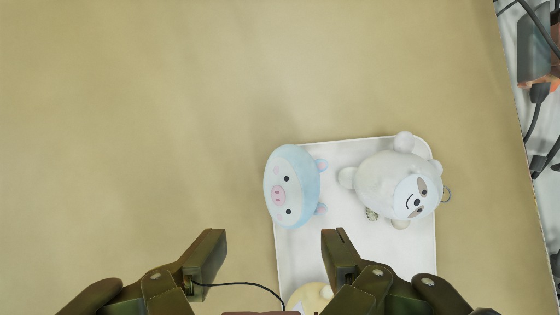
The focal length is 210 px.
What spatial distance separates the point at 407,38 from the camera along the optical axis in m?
0.288

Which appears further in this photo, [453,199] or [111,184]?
[111,184]

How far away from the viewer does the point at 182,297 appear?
0.079 meters

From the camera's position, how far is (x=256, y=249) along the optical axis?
324mm

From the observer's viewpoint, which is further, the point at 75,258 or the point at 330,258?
the point at 75,258

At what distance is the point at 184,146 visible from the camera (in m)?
0.315

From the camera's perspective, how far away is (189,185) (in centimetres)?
32.0

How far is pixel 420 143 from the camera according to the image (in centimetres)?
28.5

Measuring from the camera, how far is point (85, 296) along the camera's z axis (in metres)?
0.086

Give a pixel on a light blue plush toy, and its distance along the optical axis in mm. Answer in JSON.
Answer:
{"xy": [289, 203], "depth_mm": 242}

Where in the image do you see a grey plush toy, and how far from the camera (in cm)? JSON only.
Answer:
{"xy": [420, 191], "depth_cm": 22.1}

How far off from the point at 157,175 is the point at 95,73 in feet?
0.565

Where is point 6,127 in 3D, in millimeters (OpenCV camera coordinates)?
(-417, -45, 326)

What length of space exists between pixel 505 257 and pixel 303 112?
0.358m

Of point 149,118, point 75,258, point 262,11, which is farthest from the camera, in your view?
point 75,258

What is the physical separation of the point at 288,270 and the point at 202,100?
0.281 meters

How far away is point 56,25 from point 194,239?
14.56 inches

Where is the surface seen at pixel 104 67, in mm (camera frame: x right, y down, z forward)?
(-255, -131, 311)

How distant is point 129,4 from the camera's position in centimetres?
30.1
